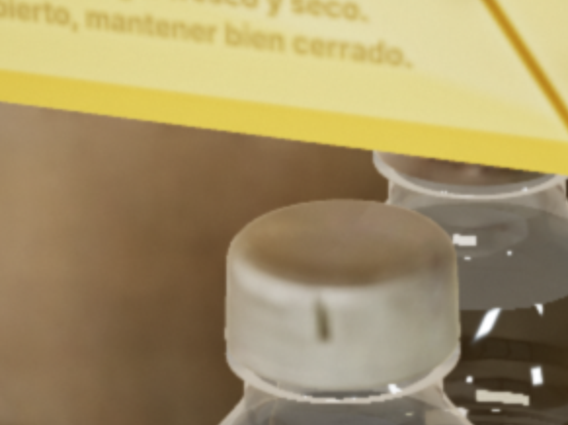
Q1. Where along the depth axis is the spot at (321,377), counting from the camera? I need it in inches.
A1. 16.4 in.

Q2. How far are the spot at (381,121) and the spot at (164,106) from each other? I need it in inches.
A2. 0.6 in.

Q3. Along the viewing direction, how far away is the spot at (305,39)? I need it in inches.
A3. 9.0 in.

